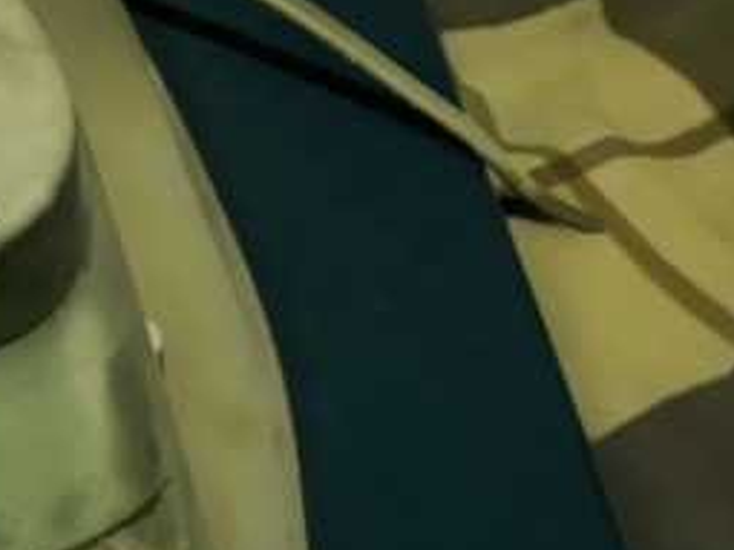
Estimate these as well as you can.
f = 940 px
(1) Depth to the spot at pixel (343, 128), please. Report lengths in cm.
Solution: 26.0 centimeters
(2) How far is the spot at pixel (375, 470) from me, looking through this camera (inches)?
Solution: 7.9 inches
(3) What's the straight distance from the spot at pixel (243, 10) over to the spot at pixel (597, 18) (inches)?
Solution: 6.0 inches
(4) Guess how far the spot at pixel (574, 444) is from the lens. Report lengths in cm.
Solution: 21.7 centimeters
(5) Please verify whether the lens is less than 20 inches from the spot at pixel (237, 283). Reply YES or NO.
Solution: YES
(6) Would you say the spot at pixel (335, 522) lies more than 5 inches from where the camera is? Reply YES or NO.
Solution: YES
